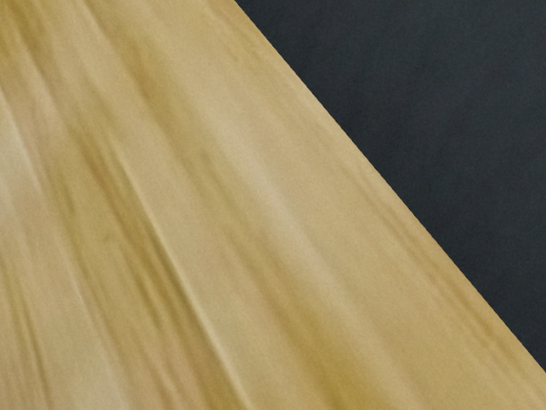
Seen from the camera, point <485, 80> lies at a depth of 2.1 m.
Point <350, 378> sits 1.0 m from the camera.
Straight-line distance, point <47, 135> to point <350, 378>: 0.7 m.
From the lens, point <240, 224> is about 1.2 m away.
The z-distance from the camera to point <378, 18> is 2.4 m.
